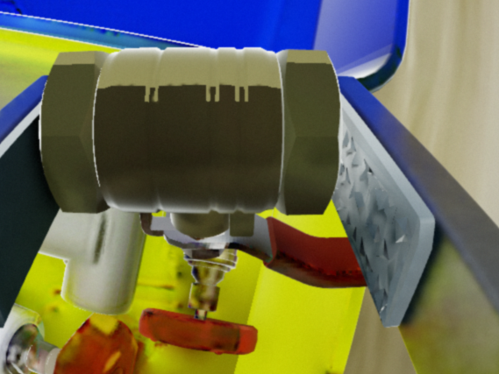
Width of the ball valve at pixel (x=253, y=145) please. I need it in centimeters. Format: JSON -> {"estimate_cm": 4.9}
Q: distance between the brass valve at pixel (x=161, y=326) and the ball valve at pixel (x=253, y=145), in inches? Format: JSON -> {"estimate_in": 4.3}
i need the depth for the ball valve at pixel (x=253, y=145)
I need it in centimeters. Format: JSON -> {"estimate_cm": 6.7}
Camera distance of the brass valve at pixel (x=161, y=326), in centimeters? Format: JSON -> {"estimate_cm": 15.0}
